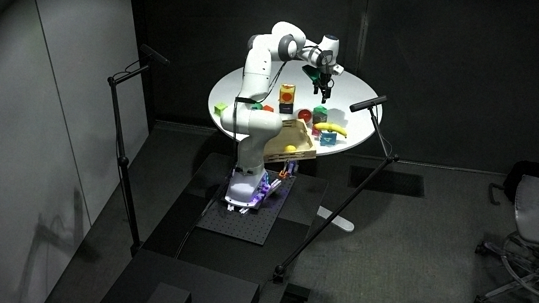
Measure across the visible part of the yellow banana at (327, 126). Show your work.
Physical size: about 15.7 cm
Endpoints: (317, 123), (346, 133)
Size in pixels = sqrt((346 - 317)^2 + (133 - 123)^2) = 31 px
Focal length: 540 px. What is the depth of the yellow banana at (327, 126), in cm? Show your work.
Distance from the camera = focal length * physical size / size in pixels = 540 * 15.7 / 31 = 273.5 cm
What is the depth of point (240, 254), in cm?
213.6
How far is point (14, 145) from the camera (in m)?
2.40
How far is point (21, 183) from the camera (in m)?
2.50
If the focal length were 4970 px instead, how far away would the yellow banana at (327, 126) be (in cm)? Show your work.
Distance from the camera = focal length * physical size / size in pixels = 4970 * 15.7 / 31 = 2517.1 cm
